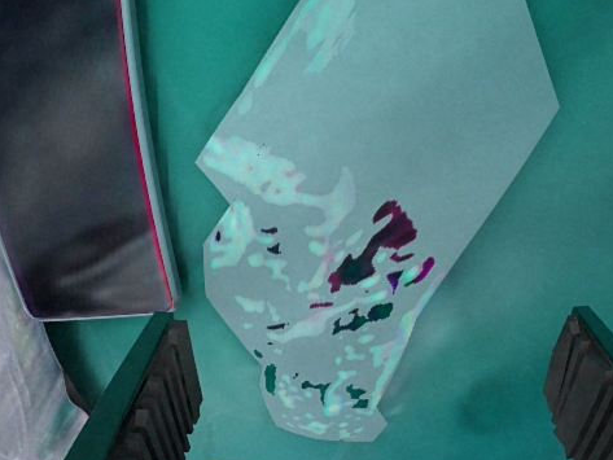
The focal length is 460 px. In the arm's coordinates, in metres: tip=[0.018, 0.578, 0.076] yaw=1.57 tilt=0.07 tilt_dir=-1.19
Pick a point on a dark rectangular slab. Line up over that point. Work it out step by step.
Dark rectangular slab: at (105, 262)
Spot straight below the gripper: (373, 223)
Offset right in the image ~ -0.103 m
Offset up in the image ~ -0.018 m
Image right, in the arm's axes = (cos(yaw), sin(yaw)) = (cos(1.57), sin(1.57)) = (0.001, 1.000)
Image up, in the arm's axes = (-sin(yaw), cos(yaw)) = (-1.000, 0.001)
Move = offset right * image right + offset up * image up = -0.103 * (0.001, 1.000) + (-0.018) * (-1.000, 0.001) = (0.018, -0.103) m
Goal = tip + move = (0.018, 0.578) + (0.018, -0.103) = (0.036, 0.475) m
Distance to move = sqrt(0.018**2 + (-0.103)**2) = 0.105 m
Lined up to begin with (within 0.02 m)? 0.105 >= 0.02, so no
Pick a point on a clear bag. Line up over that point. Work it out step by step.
Clear bag: at (372, 160)
Spot straight below the gripper: (373, 223)
Offset right in the image ~ -0.001 m
Offset up in the image ~ 0.023 m
Image right, in the arm's axes = (cos(yaw), sin(yaw)) = (cos(1.57), sin(1.57)) = (0.001, 1.000)
Image up, in the arm's axes = (-sin(yaw), cos(yaw)) = (-1.000, 0.001)
Move = offset right * image right + offset up * image up = -0.001 * (0.001, 1.000) + 0.023 * (-1.000, 0.001) = (-0.023, -0.001) m
Goal = tip + move = (0.018, 0.578) + (-0.023, -0.001) = (-0.005, 0.577) m
Distance to move = sqrt((-0.023)**2 + (-0.001)**2) = 0.023 m
Lined up to begin with (within 0.02 m)? 0.023 >= 0.02, so no
